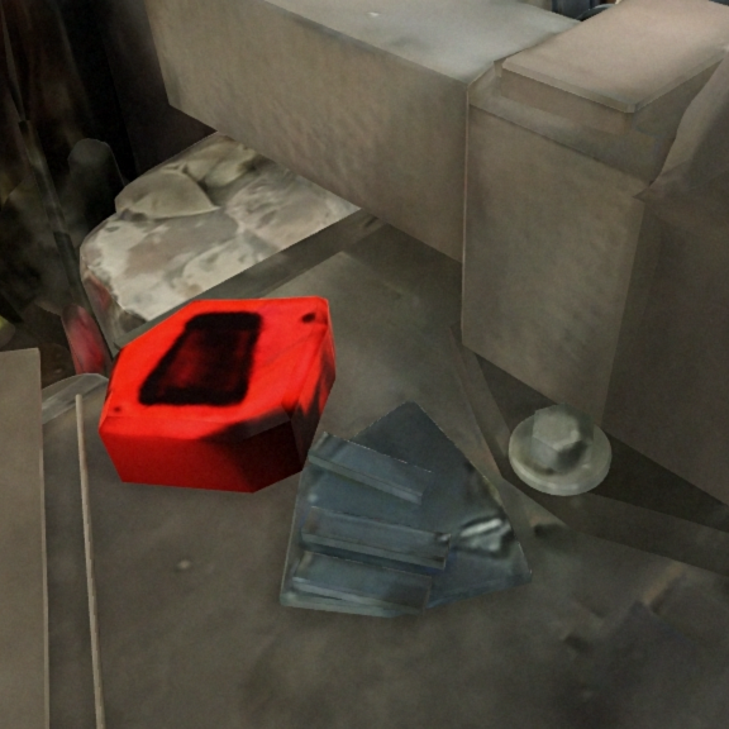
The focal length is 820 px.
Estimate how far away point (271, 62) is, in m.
0.307
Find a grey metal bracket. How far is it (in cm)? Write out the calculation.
Pixel: (376, 548)
Edge pixels: (287, 547), (492, 483)
Span in the image = √((492 − 287)² + (547 − 483)²) = 215 px
True span ≈ 6.5 cm
Depth = focal length × true span ÷ span in the image = 820 × 6.5 ÷ 215 = 24.8 cm
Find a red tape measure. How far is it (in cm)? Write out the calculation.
Pixel: (215, 372)
Edge pixels: (106, 394), (328, 394)
Span in the image = 328 − 106 = 222 px
True span ≈ 6.9 cm
Depth = focal length × true span ÷ span in the image = 820 × 6.9 ÷ 222 = 25.5 cm
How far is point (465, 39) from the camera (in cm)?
27.1
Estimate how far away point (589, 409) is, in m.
0.262
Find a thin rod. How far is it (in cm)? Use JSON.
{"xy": [99, 705], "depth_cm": 20.8}
